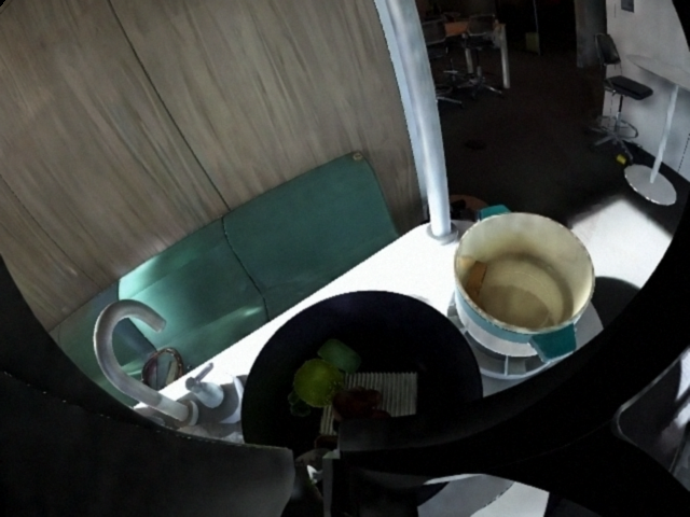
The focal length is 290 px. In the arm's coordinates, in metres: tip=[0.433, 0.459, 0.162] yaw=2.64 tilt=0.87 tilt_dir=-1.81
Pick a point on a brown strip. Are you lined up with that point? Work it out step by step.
Brown strip: at (478, 268)
Spot straight below the gripper: (391, 470)
Gap right in the image ≈ 0.102 m
Gap up in the image ≈ 0.168 m
Image right, in the arm's axes = (cos(yaw), sin(yaw)) = (cos(2.64), sin(2.64)) = (-0.877, 0.481)
Image up, in the arm's axes = (-sin(yaw), cos(yaw)) = (-0.481, -0.877)
Move = gap right × image right + gap up × image up = 0.102 × (-0.877, 0.481) + 0.168 × (-0.481, -0.877) = (-0.170, -0.098) m
Target = tip + move = (0.433, 0.459) + (-0.170, -0.098) = (0.263, 0.361) m
Distance to move = √((-0.170)² + (-0.098)²) = 0.196 m
Lined up (within 0.02 m)? 0.196 ≥ 0.02, so no
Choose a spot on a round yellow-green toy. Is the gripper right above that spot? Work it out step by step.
Round yellow-green toy: at (313, 390)
Spot straight below the gripper: (391, 470)
Gap right in the image ≈ -0.052 m
Gap up in the image ≈ 0.064 m
Image right, in the arm's axes = (cos(yaw), sin(yaw)) = (cos(2.64), sin(2.64)) = (-0.877, 0.481)
Image up, in the arm's axes = (-sin(yaw), cos(yaw)) = (-0.481, -0.877)
Move = gap right × image right + gap up × image up = -0.052 × (-0.877, 0.481) + 0.064 × (-0.481, -0.877) = (0.015, -0.081) m
Target = tip + move = (0.433, 0.459) + (0.015, -0.081) = (0.448, 0.378) m
Distance to move = √(0.015² + (-0.081)²) = 0.082 m
Lined up (within 0.02 m)? 0.082 ≥ 0.02, so no
